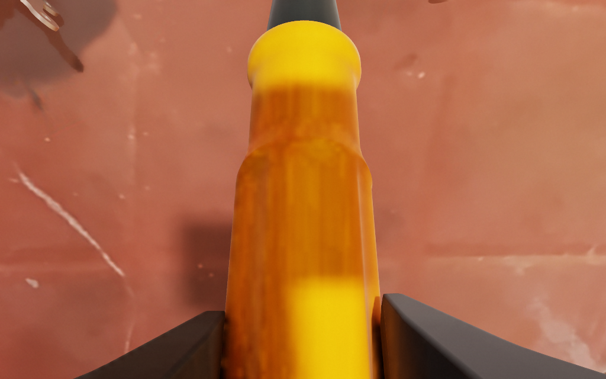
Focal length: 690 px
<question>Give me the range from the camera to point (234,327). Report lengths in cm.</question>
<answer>8.7</answer>
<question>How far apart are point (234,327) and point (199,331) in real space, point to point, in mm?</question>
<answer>12</answer>
